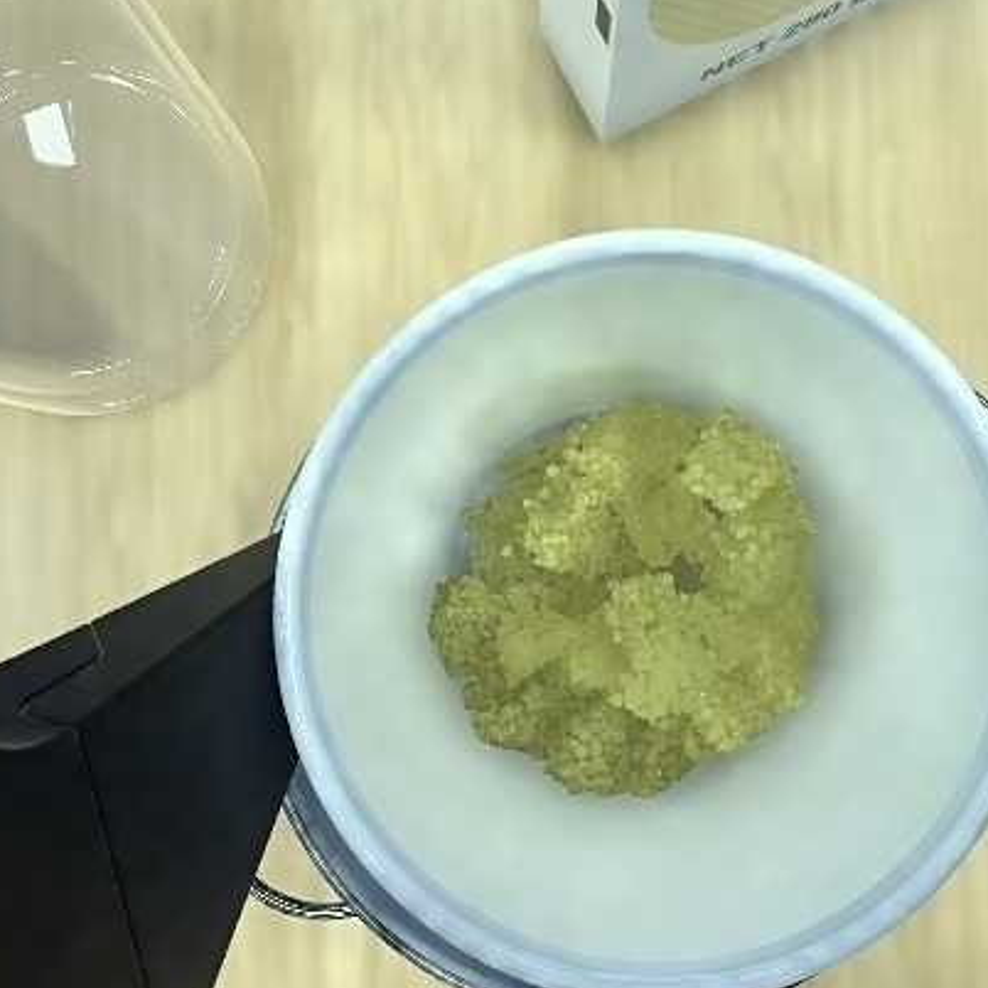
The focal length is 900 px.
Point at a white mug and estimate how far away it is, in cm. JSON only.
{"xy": [922, 446], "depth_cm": 9.6}
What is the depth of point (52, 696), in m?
0.062
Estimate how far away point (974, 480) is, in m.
0.089
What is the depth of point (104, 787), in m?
0.062
